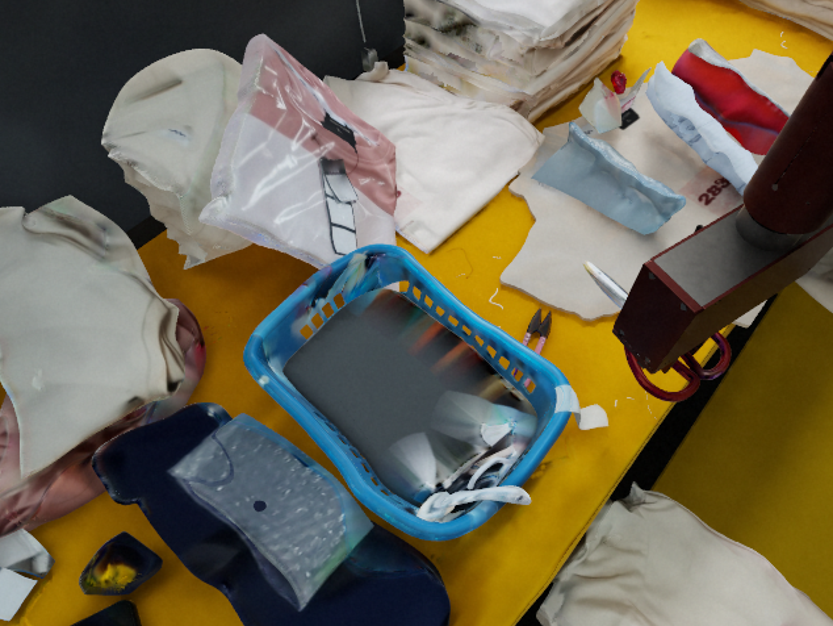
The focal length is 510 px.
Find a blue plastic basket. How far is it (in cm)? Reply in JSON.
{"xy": [396, 266], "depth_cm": 56.9}
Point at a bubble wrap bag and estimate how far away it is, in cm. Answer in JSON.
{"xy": [305, 521], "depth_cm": 44.5}
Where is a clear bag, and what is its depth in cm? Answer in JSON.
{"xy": [301, 190], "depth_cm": 55.9}
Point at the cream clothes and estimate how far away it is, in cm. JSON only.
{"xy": [88, 307], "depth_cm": 51.9}
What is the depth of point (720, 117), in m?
0.72
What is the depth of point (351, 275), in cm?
56.7
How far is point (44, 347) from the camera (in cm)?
51.3
